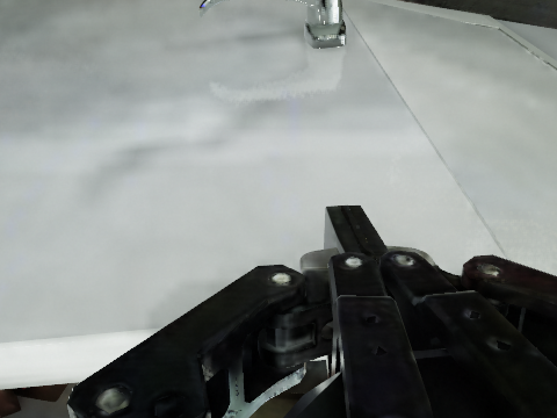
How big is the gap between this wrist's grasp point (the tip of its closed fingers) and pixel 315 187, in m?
0.07

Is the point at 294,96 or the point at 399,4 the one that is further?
the point at 399,4

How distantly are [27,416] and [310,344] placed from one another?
672 mm

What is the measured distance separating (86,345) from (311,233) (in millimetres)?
93

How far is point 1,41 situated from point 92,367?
418mm

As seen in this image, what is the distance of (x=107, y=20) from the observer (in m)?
0.51

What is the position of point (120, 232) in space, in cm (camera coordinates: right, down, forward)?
(-6.8, 1.0, 21.8)

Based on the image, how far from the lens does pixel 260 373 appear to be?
122 millimetres

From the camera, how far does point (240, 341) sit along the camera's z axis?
10.4 centimetres

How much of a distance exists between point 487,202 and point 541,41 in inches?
30.64

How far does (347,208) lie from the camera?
16.4 centimetres

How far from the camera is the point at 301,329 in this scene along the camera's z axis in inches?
4.77

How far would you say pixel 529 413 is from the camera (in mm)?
75

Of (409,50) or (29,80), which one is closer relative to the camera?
(29,80)

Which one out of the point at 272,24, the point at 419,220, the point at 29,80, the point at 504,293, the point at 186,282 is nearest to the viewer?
the point at 504,293

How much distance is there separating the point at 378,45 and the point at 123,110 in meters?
0.51

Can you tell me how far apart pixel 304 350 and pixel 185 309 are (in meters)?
0.07

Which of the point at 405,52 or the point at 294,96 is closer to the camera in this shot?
the point at 294,96

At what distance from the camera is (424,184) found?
231mm

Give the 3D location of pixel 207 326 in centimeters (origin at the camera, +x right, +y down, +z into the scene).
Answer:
(-1.4, 2.3, 10.1)

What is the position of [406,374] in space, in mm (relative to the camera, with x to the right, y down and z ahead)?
(20, 26, 82)

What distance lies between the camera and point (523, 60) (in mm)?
863

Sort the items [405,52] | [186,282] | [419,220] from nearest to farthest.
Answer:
[186,282]
[419,220]
[405,52]

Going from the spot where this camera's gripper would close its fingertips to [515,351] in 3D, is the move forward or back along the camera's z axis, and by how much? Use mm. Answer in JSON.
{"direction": "back", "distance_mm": 84}

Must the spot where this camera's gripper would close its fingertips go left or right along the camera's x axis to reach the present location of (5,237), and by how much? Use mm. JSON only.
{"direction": "left", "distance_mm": 140}

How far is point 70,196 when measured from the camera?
0.802 feet

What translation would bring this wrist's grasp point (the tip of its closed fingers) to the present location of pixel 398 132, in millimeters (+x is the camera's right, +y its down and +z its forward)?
(42, -47, 99)
